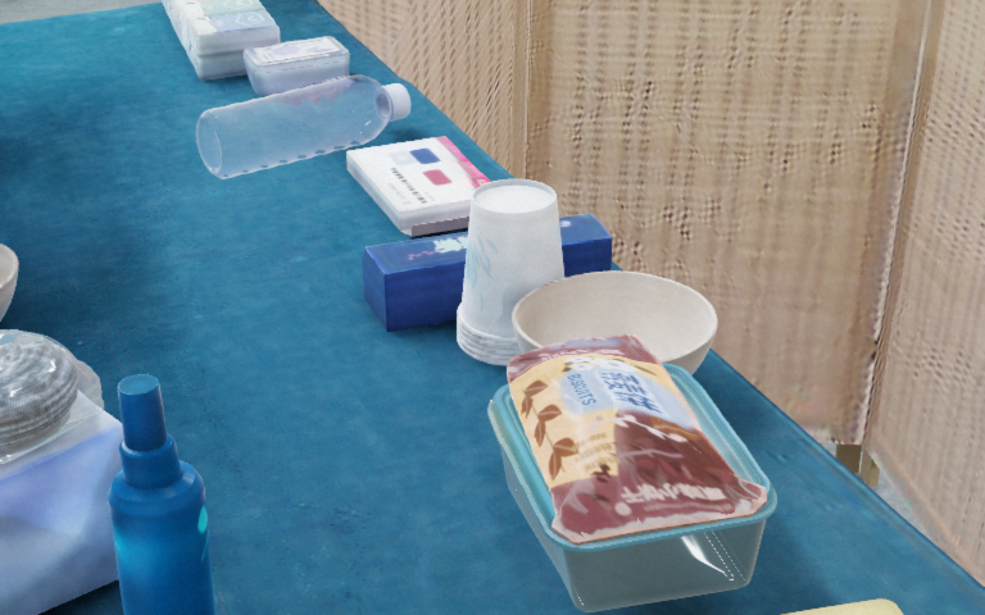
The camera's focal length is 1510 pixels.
how wide would u say the clear plastic bottle located at (225, 130) is
A) 5.6 cm B) 34.9 cm C) 10.3 cm D) 18.9 cm
A)

How do the clear plastic bottle located at (225, 130) and the snack bag compare, which is closer to the camera?
A) the snack bag B) the clear plastic bottle
A)

Checking: how far is the snack bag located at (600, 452) from the small blue bottle located at (172, 536)?
A) 42.6 cm B) 193.9 cm C) 20.0 cm D) 90.9 cm
C)

Along whichever side is longest, how long is the clear plastic bottle located at (225, 130)?
A) 11.2 cm B) 7.7 cm C) 5.3 cm D) 16.4 cm
D)

